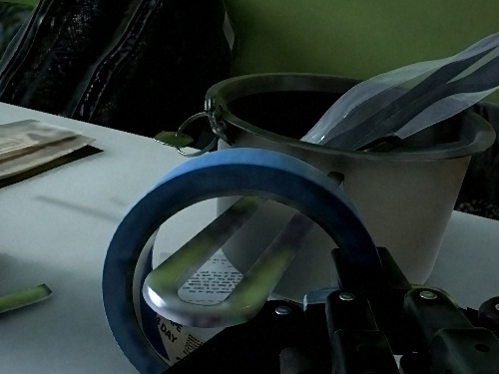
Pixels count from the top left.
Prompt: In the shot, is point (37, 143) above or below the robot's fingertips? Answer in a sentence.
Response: Point (37, 143) appears above the robot's fingertips in the shot.

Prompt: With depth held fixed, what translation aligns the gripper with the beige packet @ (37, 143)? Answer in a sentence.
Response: Depth aside, aligning with the beige packet @ (37, 143) needs a move of 25.3 cm left and 1.1 cm up.

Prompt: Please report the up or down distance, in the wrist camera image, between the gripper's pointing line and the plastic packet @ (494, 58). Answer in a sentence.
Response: From the hand camera's perspective, the plastic packet @ (494, 58) is offset from the gripper centerline by 8.2 cm up.

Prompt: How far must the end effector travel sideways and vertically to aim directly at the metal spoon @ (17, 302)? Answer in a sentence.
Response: To aim the arm at the metal spoon @ (17, 302), jog it 17.1 cm left and 4.7 cm down.

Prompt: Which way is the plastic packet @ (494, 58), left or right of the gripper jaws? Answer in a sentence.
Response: Relative to the gripper, the plastic packet @ (494, 58) is on the right.

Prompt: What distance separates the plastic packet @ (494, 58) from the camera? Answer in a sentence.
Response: The distance from the camera to the plastic packet @ (494, 58) is 28.3 cm.

